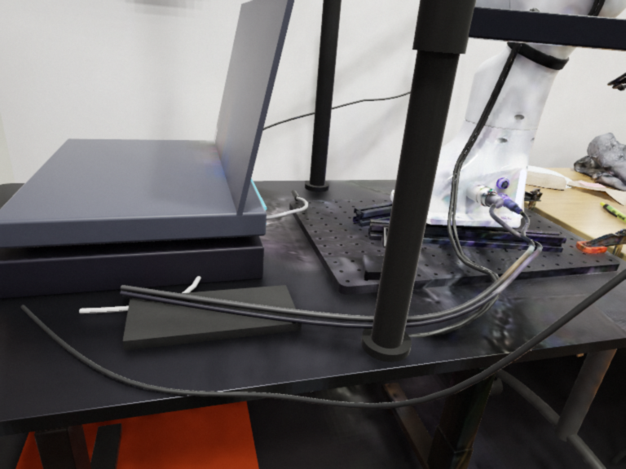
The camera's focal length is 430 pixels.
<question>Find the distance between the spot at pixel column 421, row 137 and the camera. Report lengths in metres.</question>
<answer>0.352 m</answer>
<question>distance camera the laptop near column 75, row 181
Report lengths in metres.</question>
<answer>0.571 m</answer>
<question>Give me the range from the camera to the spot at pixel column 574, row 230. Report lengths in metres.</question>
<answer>0.836 m</answer>
